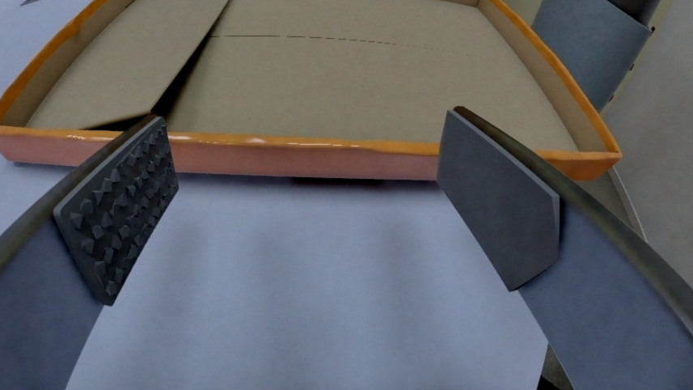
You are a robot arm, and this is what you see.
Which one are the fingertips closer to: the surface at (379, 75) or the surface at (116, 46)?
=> The surface at (379, 75).
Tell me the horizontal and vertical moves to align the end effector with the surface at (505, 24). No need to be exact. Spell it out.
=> Right twenty centimetres and up five centimetres.
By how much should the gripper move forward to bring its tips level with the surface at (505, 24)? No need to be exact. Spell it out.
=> Twenty centimetres.
